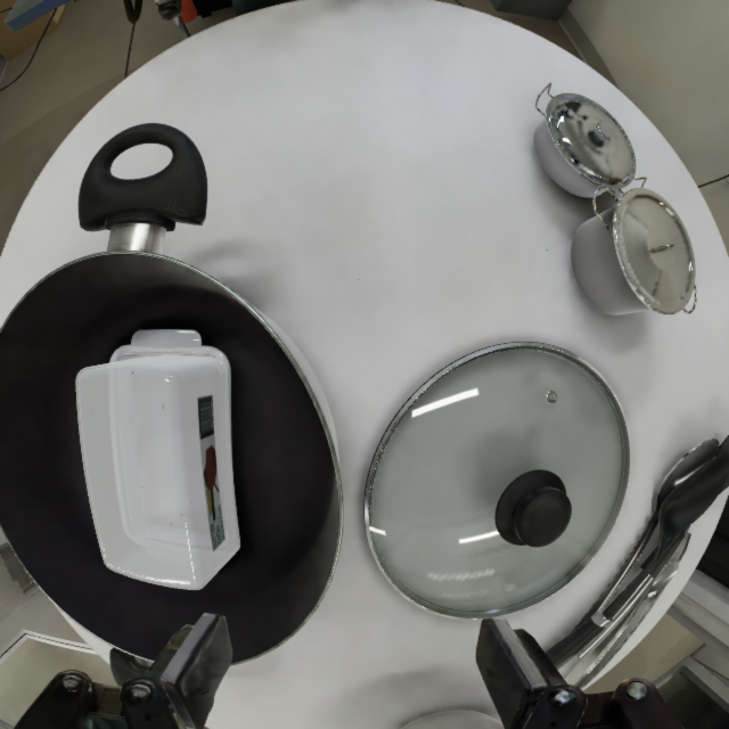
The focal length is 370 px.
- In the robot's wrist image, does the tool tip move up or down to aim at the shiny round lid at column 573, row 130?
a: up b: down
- a
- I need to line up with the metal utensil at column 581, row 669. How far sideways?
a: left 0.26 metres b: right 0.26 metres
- b
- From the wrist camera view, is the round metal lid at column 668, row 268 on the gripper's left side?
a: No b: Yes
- a
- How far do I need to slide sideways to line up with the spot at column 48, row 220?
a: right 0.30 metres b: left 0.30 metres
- b
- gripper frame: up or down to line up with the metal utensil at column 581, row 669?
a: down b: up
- a
